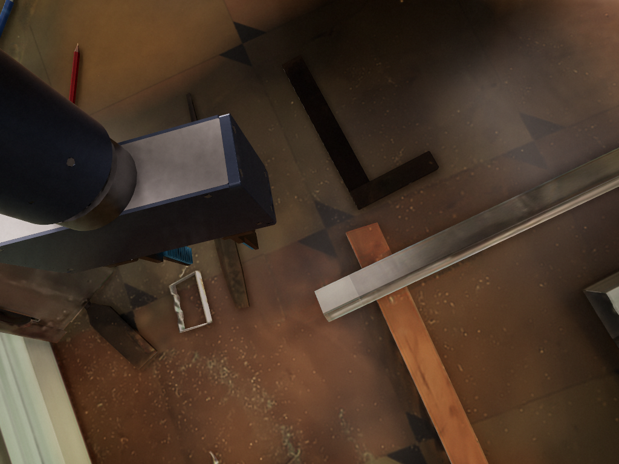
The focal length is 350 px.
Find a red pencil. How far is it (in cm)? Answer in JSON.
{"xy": [71, 98], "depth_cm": 54.2}
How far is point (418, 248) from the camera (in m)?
0.438
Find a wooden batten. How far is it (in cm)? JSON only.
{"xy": [453, 441], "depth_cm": 41.8}
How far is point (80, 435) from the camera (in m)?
0.497
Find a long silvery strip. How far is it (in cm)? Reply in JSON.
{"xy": [361, 283], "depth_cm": 43.4}
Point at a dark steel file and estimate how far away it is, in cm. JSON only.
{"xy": [222, 248], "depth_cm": 49.9}
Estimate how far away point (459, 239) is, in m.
0.428
